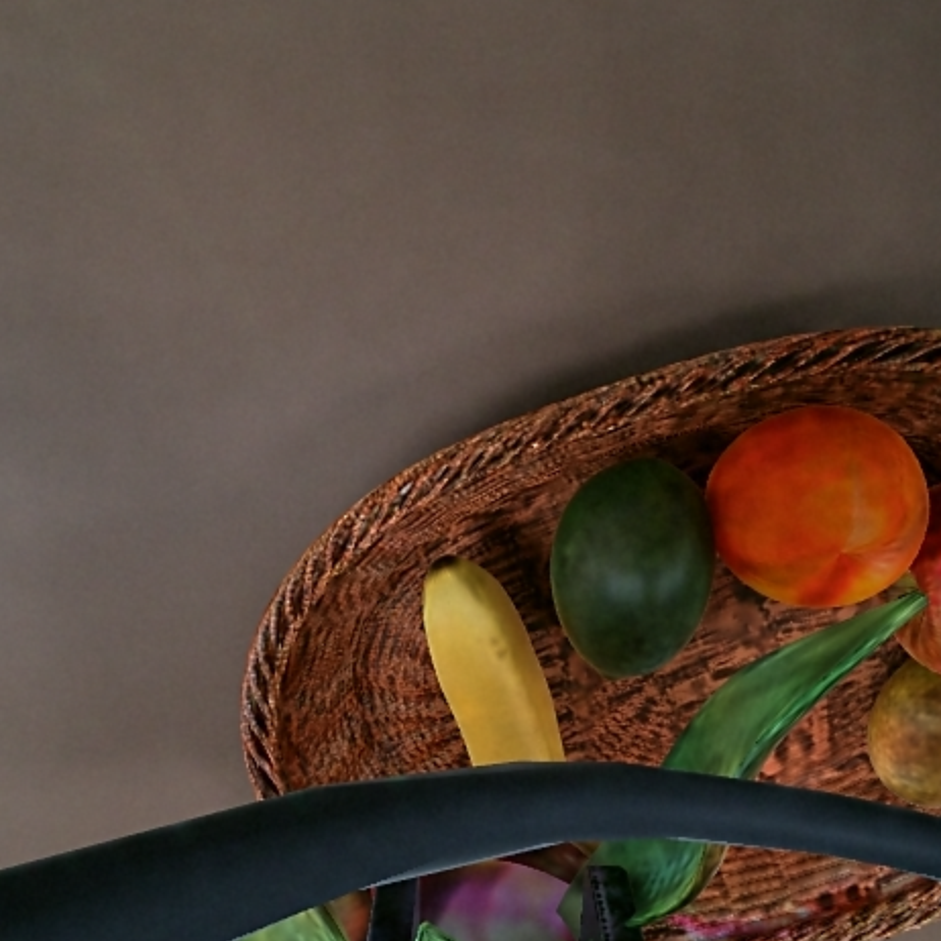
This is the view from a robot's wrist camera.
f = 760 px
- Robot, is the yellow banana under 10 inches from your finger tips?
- yep
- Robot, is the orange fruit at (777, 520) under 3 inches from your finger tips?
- nope
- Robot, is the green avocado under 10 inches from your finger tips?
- yep
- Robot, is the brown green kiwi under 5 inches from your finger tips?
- nope
